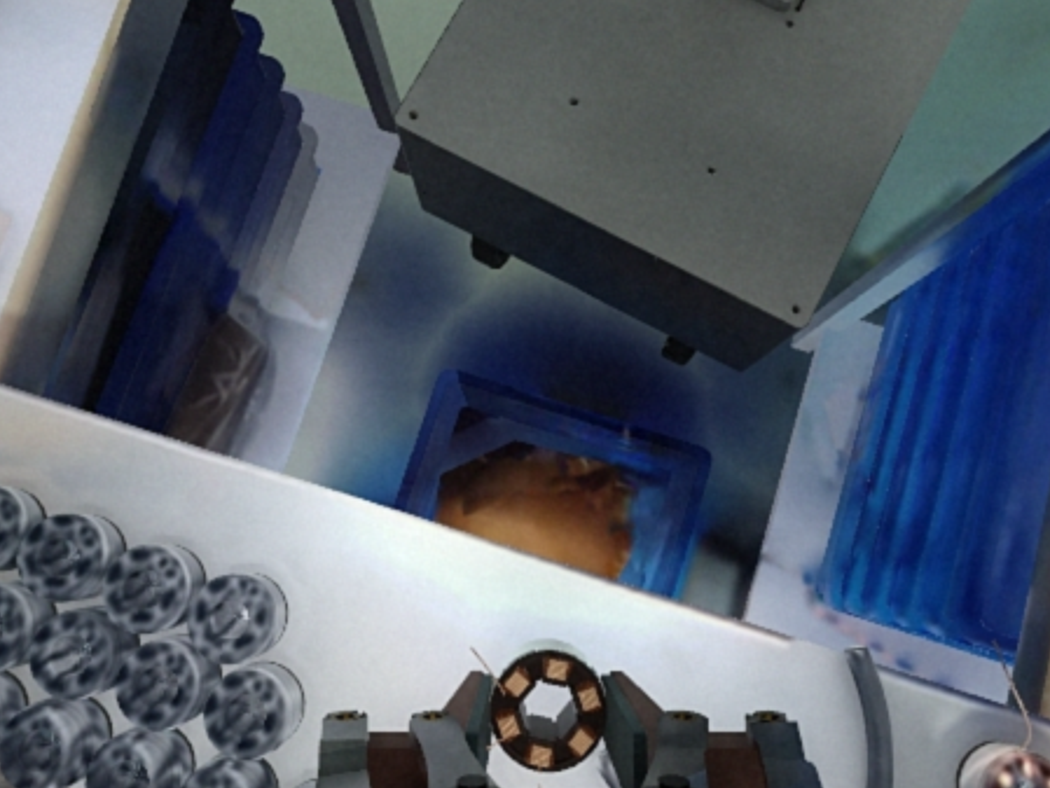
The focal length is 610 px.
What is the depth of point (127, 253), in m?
0.64
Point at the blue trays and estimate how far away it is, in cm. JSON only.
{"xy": [239, 78], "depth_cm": 72.3}
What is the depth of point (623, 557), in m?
1.06
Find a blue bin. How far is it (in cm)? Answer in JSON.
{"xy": [457, 419], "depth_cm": 109.1}
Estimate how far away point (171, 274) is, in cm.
73.4
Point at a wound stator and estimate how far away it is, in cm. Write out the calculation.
Position in the image: (578, 723)
Opposite edges: (491, 713), (605, 696)
Size in the image = √((605 - 491)² + (713 - 696)²) = 115 px
Physical size ≈ 3.4 cm
Depth = focal length × physical size / size in the image = 610 × 3.4 / 115 = 18.0 cm
